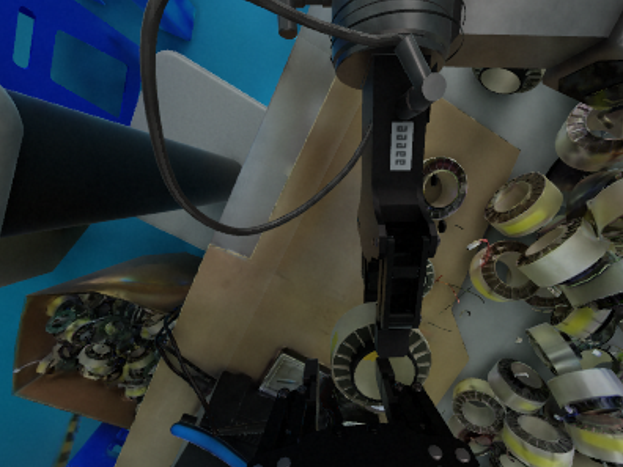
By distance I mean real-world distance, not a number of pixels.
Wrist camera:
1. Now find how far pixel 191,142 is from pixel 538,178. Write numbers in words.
eight hundred eighteen millimetres
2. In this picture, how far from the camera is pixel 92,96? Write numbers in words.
one thousand fifty-six millimetres
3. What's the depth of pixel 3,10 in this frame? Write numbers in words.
six hundred fourteen millimetres
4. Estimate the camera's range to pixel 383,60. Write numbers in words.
one hundred seventeen millimetres
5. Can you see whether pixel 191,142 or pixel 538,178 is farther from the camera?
pixel 191,142
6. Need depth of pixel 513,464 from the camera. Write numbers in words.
two hundred eighty-nine millimetres
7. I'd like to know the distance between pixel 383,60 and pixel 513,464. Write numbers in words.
five hundred five millimetres
